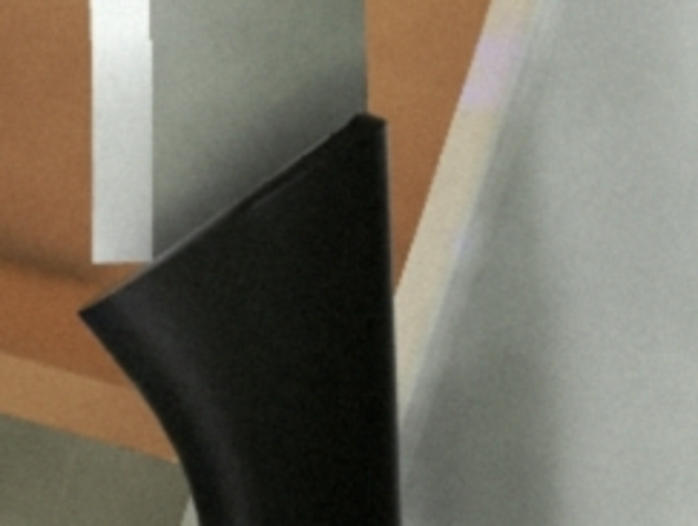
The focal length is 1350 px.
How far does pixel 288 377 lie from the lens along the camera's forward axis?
11.5cm

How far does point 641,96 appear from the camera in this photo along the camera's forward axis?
178mm

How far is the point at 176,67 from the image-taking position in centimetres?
11.9

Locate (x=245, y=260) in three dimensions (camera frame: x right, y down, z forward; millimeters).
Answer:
(-9, 0, 113)

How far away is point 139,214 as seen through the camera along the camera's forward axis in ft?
0.395

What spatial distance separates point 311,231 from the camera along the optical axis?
114 millimetres

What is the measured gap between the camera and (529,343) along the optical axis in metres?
0.181

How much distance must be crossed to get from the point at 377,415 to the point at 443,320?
0.064m

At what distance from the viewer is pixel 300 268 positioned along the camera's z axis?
0.374 ft

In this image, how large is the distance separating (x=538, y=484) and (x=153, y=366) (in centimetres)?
8.4

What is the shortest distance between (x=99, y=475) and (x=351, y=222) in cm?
97.8

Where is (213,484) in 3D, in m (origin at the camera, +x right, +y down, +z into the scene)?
(-0.012, 0.019, 0.117)

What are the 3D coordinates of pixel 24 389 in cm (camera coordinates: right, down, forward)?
(-6.1, 2.4, 24.9)

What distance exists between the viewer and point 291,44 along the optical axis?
0.119m

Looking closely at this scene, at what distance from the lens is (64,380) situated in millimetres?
250
